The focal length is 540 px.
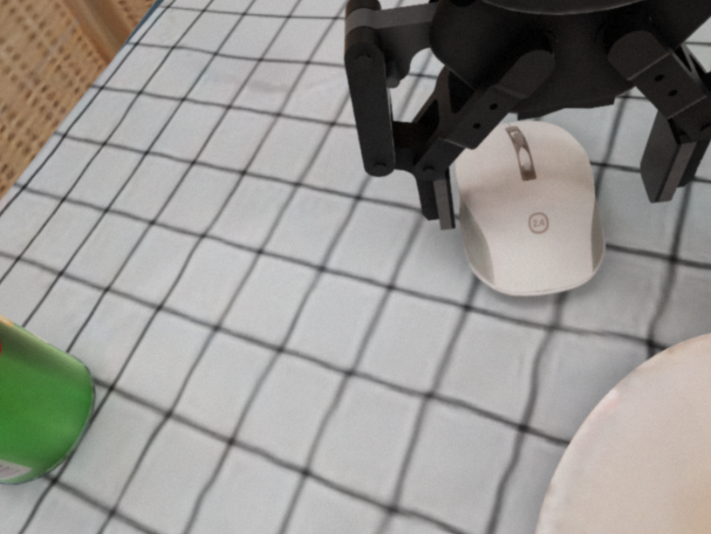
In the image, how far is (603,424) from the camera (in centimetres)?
18.1

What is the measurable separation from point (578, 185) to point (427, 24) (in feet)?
0.35

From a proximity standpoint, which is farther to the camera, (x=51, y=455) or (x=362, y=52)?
(x=51, y=455)

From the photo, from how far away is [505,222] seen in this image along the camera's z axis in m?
0.23

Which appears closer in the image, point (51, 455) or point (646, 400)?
point (646, 400)

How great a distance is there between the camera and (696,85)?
6.70 inches

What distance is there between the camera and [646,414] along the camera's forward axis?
186 mm

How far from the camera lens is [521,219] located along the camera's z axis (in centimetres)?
22.8

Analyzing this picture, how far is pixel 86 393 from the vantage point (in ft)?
0.85

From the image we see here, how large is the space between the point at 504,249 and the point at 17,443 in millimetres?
224

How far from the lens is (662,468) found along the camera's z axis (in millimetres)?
183

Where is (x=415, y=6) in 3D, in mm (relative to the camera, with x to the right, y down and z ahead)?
(19, -80, 171)

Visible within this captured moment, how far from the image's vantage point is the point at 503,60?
0.17m

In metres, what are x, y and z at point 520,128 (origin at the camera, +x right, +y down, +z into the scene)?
(0.081, -0.068, 0.271)

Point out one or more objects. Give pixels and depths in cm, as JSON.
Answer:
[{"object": "white mouse", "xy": [546, 213], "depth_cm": 22.6}]

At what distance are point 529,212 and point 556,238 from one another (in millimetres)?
15

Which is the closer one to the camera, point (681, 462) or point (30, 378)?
point (681, 462)

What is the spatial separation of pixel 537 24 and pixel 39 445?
0.26 m
